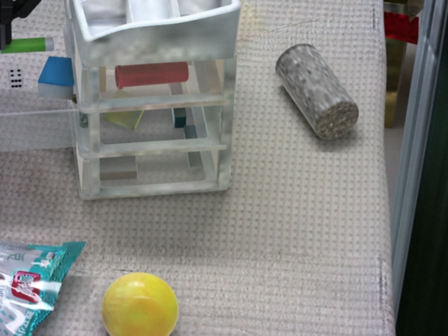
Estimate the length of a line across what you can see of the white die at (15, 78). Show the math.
True span ≈ 2.1 cm
Endpoints: (15, 68), (16, 88)
Span in pixels = √((16 − 15)² + (88 − 68)²) = 20 px
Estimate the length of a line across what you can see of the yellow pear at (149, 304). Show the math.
True span ≈ 7.3 cm
Endpoints: (101, 304), (177, 304)
Span in pixels = 177 − 101 = 76 px
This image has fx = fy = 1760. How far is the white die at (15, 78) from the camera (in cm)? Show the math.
Depth = focal length × true span ÷ span in pixels = 1760 × 2.1 ÷ 20 = 184.8 cm
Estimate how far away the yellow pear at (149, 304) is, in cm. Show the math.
Depth = focal length × true span ÷ span in pixels = 1760 × 7.3 ÷ 76 = 169.1 cm
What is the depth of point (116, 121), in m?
1.926
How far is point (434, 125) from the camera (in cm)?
229.5
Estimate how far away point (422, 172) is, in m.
2.364
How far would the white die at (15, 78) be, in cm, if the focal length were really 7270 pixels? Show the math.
Depth = focal length × true span ÷ span in pixels = 7270 × 2.1 ÷ 20 = 763.4 cm
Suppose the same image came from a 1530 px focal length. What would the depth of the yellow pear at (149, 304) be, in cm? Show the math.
Depth = focal length × true span ÷ span in pixels = 1530 × 7.3 ÷ 76 = 147.0 cm
